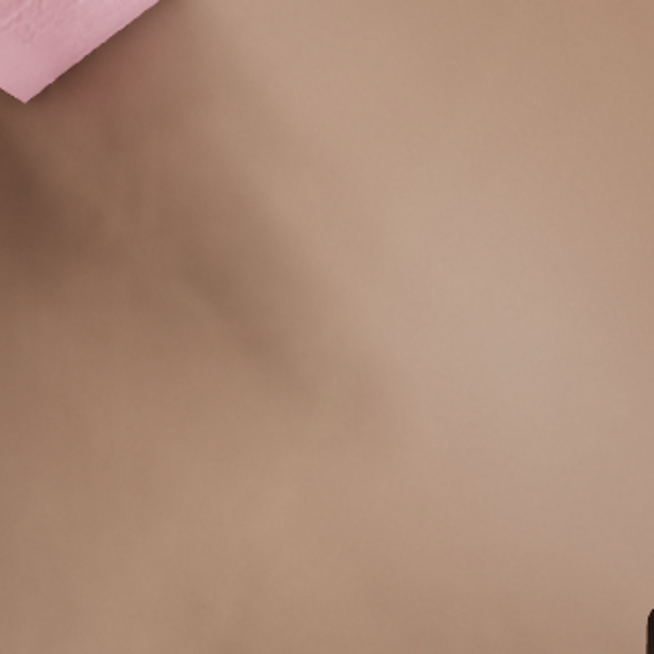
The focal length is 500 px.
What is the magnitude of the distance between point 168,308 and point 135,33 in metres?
0.085

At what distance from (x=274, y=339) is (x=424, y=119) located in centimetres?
8.2

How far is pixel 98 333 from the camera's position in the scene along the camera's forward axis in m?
0.154

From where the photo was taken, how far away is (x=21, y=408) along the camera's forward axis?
0.157m

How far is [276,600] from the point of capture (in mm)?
170

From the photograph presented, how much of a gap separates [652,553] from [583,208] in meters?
0.110

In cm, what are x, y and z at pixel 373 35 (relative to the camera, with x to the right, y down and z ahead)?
(1.3, -8.9, 14.6)

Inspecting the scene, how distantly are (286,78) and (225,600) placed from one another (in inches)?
6.57

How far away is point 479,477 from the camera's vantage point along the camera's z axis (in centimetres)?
16.7

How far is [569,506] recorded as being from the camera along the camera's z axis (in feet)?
0.558

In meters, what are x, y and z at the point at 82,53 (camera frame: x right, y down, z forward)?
(-0.075, -0.083, 0.140)

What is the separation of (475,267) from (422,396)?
0.142 ft

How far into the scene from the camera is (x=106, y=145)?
146 millimetres

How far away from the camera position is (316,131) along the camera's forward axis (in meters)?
0.149

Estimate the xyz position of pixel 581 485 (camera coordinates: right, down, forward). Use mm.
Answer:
(78, 48, 169)

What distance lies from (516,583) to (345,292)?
108 millimetres

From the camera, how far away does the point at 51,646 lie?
6.63 inches

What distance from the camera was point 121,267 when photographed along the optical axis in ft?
0.499
